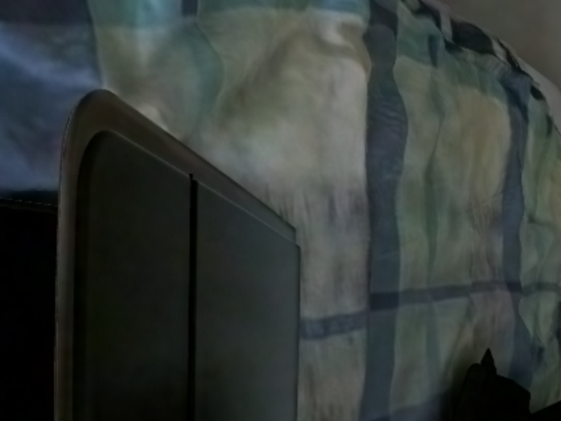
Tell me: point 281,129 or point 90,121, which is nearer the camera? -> Point 90,121
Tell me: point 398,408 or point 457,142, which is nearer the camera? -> Point 398,408
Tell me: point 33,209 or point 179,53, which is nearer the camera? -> Point 33,209
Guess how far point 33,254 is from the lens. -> ~0.210 meters
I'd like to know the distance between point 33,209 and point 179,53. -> ~0.094 meters
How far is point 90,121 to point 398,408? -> ~0.372 meters
